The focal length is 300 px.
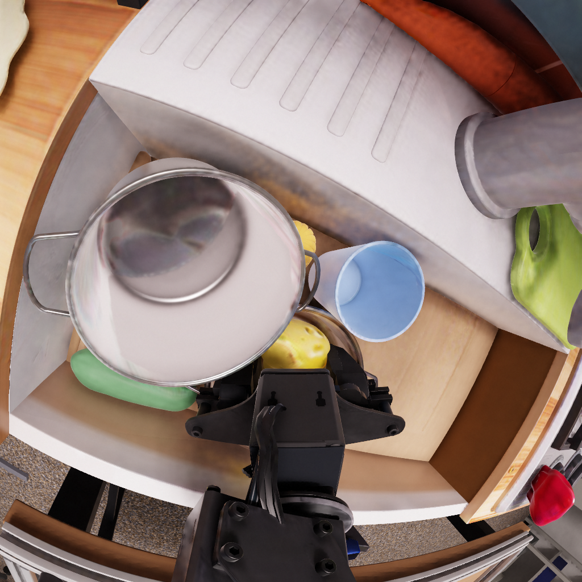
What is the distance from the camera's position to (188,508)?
693 mm

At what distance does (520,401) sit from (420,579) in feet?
0.629

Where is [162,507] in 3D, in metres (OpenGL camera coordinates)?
(-0.382, -0.644, -0.674)

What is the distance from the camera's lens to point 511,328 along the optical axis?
0.641 ft

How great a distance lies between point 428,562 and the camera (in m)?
0.193

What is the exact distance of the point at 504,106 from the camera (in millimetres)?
96

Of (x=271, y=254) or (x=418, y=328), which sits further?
(x=418, y=328)

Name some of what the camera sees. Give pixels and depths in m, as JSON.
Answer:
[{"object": "red bell pepper", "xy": [547, 507], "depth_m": 0.129}, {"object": "blue cup", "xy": [365, 276], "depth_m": 0.191}, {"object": "tall metal pot", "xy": [189, 281], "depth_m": 0.172}]

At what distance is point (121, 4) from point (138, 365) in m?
0.150

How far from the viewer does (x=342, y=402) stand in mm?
117

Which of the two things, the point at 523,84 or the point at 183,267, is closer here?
the point at 523,84

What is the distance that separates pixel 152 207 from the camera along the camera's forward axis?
140 mm

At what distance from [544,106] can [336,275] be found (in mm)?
113

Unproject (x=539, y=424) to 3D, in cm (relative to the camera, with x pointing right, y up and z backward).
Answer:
(19.6, -10.5, -16.2)

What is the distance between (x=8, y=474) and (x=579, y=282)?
1343mm

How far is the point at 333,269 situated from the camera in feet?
0.456

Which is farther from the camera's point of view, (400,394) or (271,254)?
(400,394)

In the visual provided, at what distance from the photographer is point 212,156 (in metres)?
0.125
